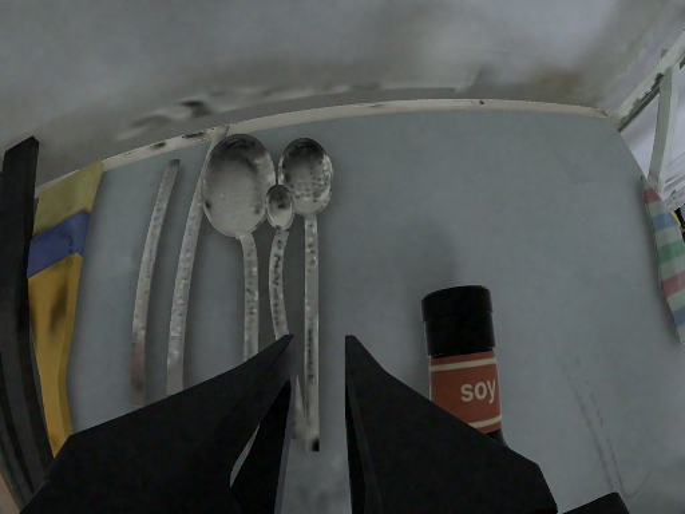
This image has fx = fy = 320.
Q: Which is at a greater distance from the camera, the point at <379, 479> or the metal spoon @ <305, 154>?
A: metal spoon @ <305, 154>
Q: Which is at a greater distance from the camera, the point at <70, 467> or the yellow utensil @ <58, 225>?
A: yellow utensil @ <58, 225>
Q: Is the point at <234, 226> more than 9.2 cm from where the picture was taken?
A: yes
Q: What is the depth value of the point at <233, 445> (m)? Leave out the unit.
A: 0.043
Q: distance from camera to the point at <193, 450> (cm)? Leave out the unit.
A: 3.2
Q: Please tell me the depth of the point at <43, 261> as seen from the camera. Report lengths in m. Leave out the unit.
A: 0.139
